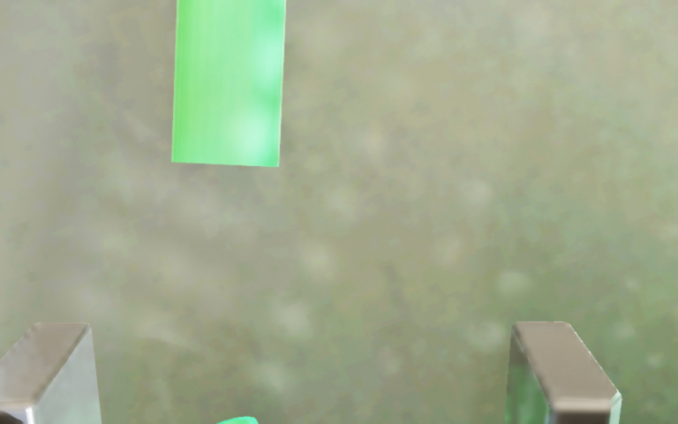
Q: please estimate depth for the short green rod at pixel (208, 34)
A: 19.3 centimetres
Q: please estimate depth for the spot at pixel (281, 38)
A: 20.4 centimetres
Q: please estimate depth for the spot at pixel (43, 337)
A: 8.8 centimetres
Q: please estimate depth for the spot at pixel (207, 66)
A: 19.3 centimetres
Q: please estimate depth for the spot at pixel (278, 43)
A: 20.2 centimetres
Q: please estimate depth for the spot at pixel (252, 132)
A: 19.7 centimetres
